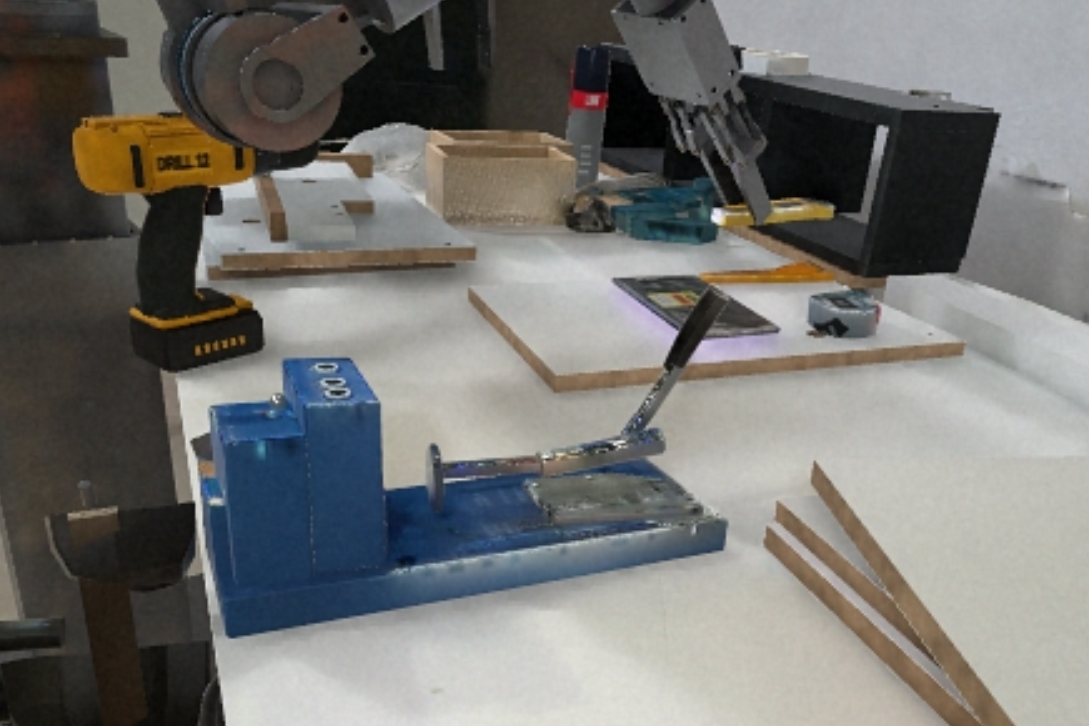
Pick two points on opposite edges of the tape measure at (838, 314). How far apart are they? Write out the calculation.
Actual span ≈ 6.3 cm
Edge pixels: (808, 314), (881, 314)
Span in the image = 881 - 808 = 73 px
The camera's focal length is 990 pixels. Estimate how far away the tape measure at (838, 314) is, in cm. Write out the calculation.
Distance = focal length × actual span / span in the image = 990 × 6.3 / 73 = 85.4 cm
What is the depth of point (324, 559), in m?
0.46
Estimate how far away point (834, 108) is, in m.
1.10
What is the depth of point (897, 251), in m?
1.08
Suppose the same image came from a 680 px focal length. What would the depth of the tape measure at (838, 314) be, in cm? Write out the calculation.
Distance = focal length × actual span / span in the image = 680 × 6.3 / 73 = 58.7 cm
